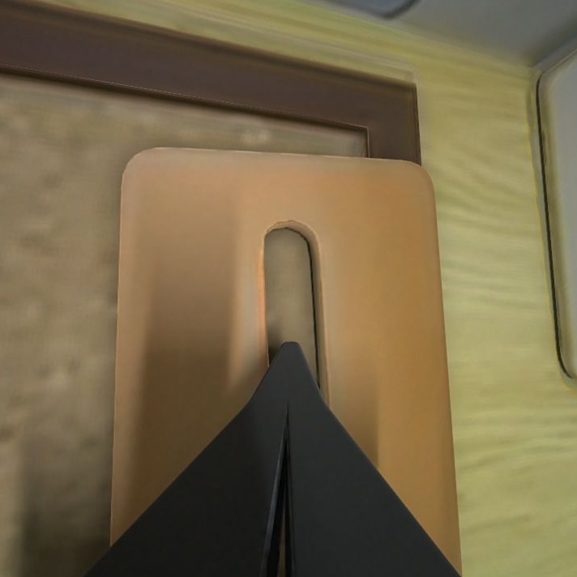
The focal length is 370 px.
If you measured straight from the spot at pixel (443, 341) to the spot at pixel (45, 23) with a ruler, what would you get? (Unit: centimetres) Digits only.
17.4
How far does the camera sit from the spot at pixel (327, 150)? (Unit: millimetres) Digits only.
150
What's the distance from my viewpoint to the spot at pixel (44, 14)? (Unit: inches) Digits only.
4.7
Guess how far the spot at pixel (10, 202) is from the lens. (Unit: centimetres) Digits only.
11.6
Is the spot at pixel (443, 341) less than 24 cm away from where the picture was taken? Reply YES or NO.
YES
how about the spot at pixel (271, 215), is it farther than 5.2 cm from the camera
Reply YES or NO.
YES
